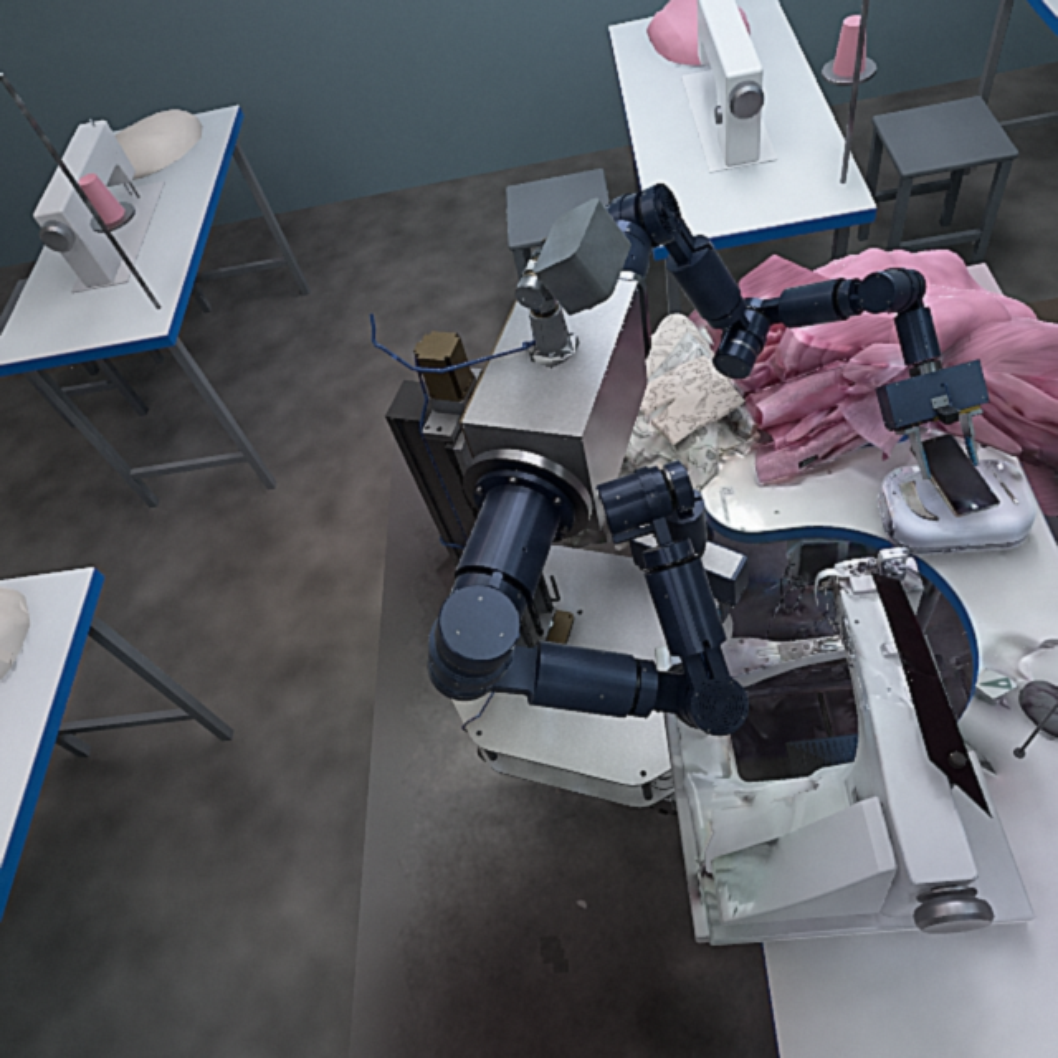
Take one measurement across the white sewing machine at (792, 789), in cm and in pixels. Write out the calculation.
Physical span ≈ 42.6 cm
Edges: (679, 828), (960, 733)
Apparent span = √((960 − 679)² + (828 − 733)²) = 297 px
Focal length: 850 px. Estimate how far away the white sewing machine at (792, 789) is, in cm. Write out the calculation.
Distance from the camera = focal length × physical span / apparent span = 850 × 42.6 / 297 = 121.9 cm
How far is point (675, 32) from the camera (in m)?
2.564
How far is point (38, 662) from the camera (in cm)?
172.1
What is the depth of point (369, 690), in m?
2.410
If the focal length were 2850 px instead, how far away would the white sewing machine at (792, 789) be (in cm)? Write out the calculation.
Distance from the camera = focal length × physical span / apparent span = 2850 × 42.6 / 297 = 408.8 cm
